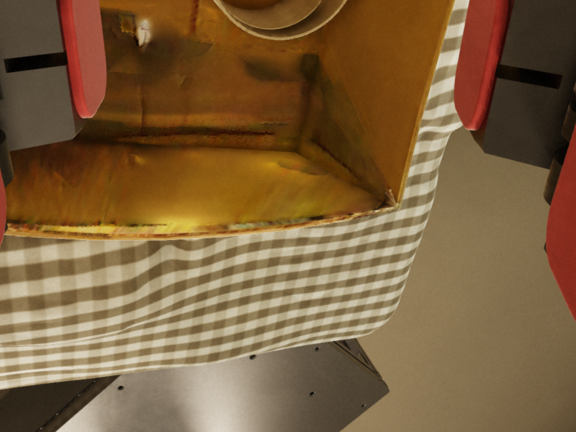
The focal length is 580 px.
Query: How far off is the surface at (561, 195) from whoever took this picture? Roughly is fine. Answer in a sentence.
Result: The estimated depth of the surface at (561, 195) from the camera is 9 centimetres.
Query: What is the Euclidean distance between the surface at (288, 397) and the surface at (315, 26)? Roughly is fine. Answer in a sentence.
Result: The surface at (288, 397) and the surface at (315, 26) are 86 centimetres apart.
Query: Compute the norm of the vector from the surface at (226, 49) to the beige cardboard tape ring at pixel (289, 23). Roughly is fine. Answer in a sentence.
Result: The 3D distance between the surface at (226, 49) and the beige cardboard tape ring at pixel (289, 23) comes to 5 centimetres.
